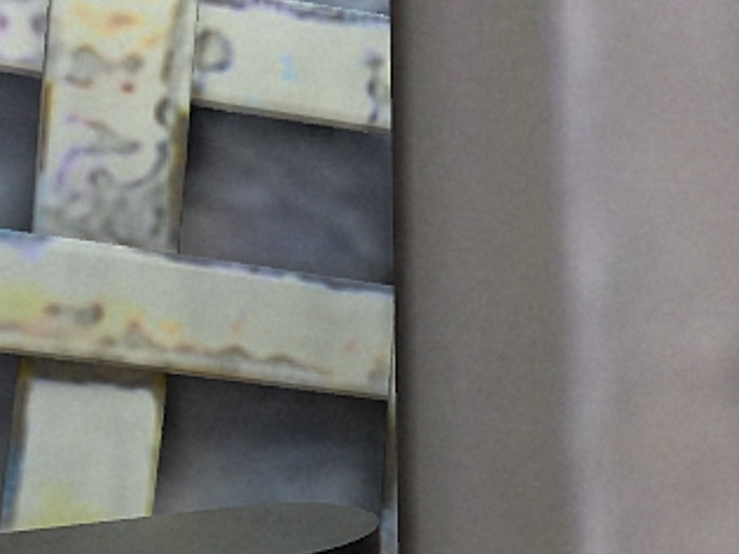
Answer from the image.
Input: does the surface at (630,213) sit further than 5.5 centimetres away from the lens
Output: yes
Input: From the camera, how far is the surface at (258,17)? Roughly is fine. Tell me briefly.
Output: 26 centimetres from the camera.
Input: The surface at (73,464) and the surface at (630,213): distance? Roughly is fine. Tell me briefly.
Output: Best guess: 19 centimetres.
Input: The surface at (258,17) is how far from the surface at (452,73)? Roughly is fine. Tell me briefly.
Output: 19 centimetres
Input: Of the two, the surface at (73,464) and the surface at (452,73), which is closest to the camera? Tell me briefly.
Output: The surface at (452,73), I think.
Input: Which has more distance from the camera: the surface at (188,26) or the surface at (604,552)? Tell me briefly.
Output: The surface at (188,26), I'd say.
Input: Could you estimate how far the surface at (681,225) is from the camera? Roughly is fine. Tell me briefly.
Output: 8 centimetres or so.
